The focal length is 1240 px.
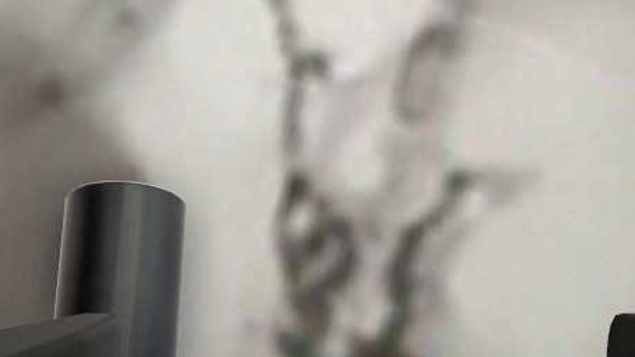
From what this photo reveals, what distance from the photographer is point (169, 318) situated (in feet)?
0.447

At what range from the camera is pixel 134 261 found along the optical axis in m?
0.135

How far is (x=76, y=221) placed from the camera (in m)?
0.138

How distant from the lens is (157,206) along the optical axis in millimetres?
138

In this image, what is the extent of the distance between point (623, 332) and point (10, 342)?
0.042 metres

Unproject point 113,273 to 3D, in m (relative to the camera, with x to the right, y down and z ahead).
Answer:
(-0.022, 0.010, 0.134)

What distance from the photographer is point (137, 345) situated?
132 millimetres

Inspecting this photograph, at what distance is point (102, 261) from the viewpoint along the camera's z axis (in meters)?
0.134

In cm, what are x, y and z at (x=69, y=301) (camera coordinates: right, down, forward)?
(-2.7, 1.3, 13.4)

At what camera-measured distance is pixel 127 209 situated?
136mm

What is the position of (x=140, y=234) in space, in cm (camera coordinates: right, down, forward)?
(-2.0, 0.6, 13.6)

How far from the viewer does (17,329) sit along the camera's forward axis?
66 millimetres

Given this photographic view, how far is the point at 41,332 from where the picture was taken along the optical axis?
6.4 cm
